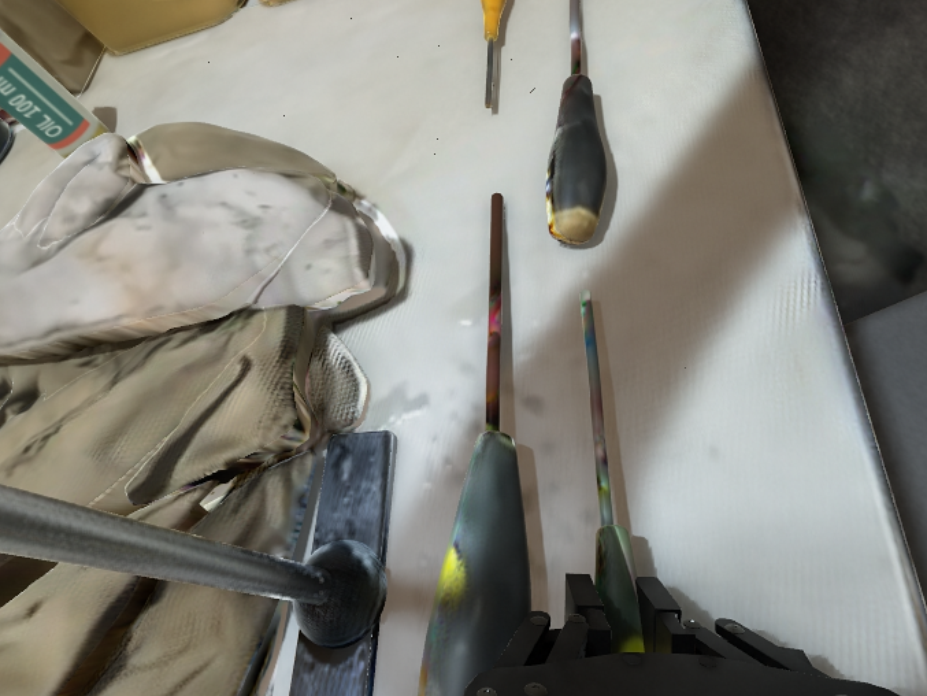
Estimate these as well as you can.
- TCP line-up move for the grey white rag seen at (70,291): 21.4cm to the left and 9.9cm up
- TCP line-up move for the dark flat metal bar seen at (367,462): 8.6cm to the left and 2.8cm up
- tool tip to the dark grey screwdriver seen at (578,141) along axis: 8.6cm
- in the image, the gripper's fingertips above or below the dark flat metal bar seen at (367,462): below
